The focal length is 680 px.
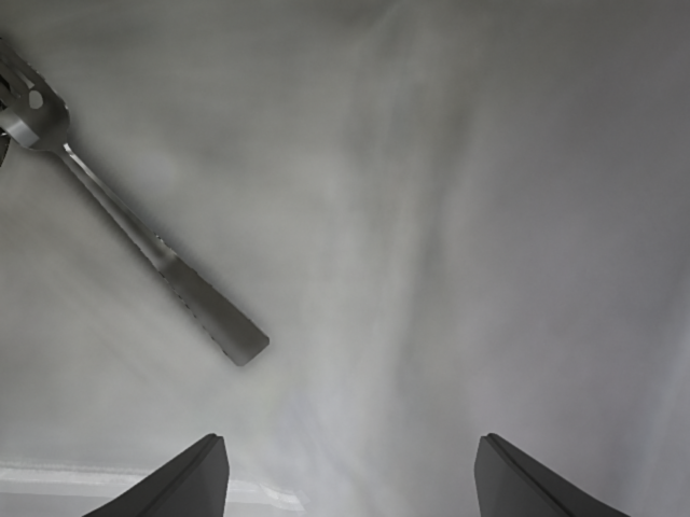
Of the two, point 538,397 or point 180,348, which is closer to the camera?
point 538,397

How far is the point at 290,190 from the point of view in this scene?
0.337 metres

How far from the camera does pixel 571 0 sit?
25.9 centimetres

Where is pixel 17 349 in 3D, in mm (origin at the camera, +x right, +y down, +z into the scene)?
(-154, 43, 318)

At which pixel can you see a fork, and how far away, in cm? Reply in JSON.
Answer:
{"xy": [39, 131], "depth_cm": 30.4}

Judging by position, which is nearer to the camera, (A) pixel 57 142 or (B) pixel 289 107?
(A) pixel 57 142

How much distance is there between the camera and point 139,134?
12.42 inches

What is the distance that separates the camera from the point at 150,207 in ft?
1.060

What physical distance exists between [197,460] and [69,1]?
0.260 metres

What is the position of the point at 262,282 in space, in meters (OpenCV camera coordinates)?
(-0.042, 0.012, 0.343)

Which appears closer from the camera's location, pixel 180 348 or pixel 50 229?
pixel 50 229

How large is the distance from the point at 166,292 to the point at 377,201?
0.114m

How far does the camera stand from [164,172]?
321mm

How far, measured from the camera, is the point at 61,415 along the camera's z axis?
32.7cm

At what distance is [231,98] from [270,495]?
20.4cm

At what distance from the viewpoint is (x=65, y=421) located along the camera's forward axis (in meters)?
0.328

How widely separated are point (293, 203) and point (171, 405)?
0.392 feet

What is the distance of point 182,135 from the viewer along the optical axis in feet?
1.049
